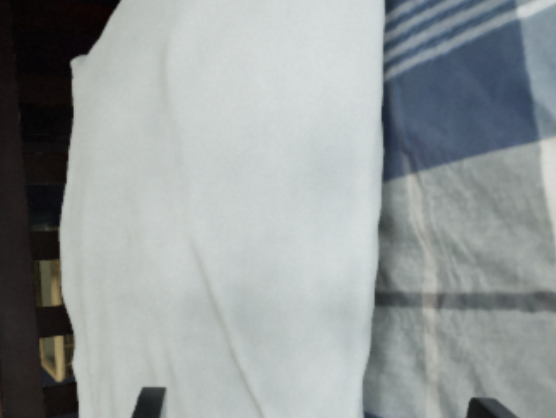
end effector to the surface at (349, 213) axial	182 mm.
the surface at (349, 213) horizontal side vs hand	Right.
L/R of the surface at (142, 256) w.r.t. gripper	Left.
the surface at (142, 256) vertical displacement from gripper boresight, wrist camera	5 mm up.
